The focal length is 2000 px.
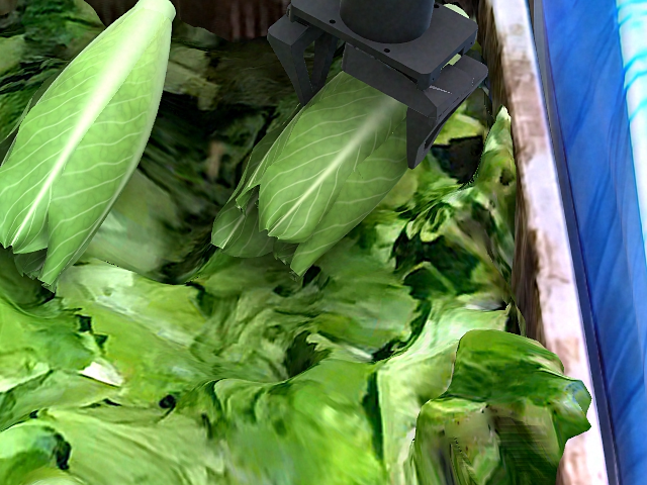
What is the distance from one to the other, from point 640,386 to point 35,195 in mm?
388

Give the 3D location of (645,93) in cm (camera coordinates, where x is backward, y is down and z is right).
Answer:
(-121.6, -9.1, 19.6)

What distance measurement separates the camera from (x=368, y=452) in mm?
1208

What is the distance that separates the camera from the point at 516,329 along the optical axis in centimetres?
125.8

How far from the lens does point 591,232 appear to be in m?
1.25

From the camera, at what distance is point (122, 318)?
126.0 cm

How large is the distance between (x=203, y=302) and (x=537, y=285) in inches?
8.77

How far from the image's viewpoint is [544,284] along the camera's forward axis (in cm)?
122.1

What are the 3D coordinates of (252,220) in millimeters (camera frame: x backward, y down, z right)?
(-1300, -14, -46)

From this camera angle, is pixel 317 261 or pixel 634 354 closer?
pixel 634 354

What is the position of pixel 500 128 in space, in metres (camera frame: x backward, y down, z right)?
(-1.295, -0.074, 0.115)

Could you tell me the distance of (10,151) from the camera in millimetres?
1279

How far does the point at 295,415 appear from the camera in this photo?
118.4 centimetres

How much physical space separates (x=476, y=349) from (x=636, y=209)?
0.13 metres

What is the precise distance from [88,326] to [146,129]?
14.1 cm

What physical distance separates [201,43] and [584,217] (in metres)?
0.38

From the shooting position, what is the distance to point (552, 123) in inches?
52.69

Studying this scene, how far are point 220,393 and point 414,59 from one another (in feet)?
0.76

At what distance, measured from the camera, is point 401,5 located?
1191 mm

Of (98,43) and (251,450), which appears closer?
(251,450)
